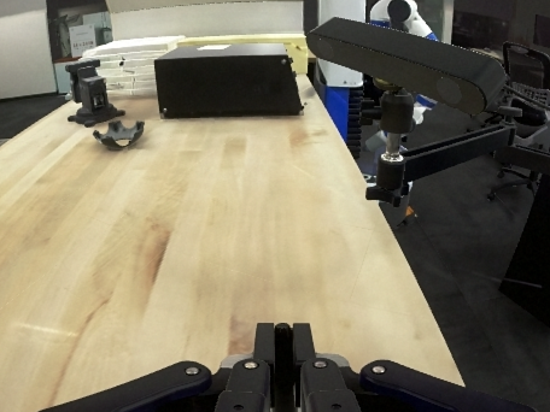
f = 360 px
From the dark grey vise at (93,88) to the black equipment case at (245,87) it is 0.38 m.
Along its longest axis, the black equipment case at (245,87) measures 0.33 m.
